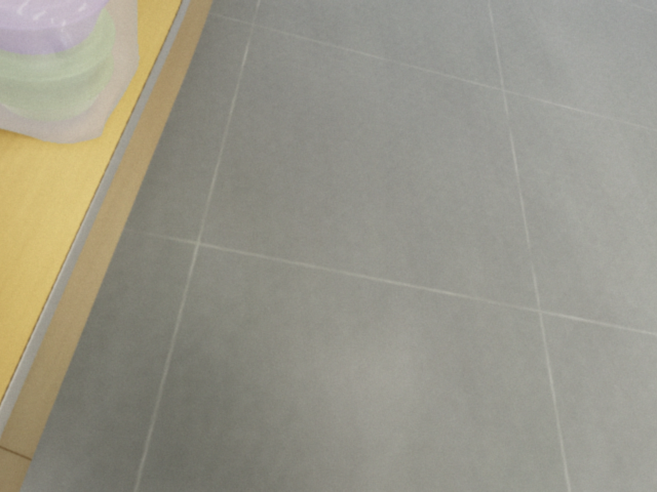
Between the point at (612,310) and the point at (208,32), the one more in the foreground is the point at (612,310).
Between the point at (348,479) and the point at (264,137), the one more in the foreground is the point at (348,479).
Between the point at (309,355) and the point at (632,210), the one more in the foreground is the point at (309,355).
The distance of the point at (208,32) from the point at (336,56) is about 275 mm.
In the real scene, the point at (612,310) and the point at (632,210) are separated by 289 mm, point to point.
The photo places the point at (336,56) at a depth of 1271 mm.
